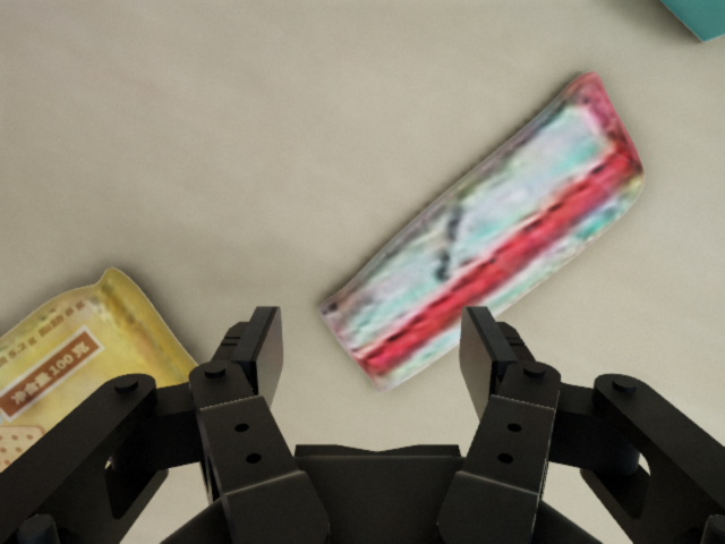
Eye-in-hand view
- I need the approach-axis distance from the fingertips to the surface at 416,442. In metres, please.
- Approximately 0.072 m
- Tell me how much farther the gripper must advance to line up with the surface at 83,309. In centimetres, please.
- Approximately 6.1 cm
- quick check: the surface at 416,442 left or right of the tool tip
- Right
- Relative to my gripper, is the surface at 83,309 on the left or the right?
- Left
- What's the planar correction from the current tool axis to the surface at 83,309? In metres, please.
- 0.124 m to the left and 0.018 m down
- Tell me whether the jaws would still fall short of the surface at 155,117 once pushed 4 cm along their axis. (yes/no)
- Yes
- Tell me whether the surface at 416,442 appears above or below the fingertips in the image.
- Below
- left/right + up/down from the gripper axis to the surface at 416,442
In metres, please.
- 0.024 m to the right and 0.095 m down
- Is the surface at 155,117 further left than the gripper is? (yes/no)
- Yes
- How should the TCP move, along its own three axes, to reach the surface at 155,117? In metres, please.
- 0.089 m to the left, 0.061 m up and 0.081 m forward
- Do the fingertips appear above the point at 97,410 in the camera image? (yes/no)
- Yes
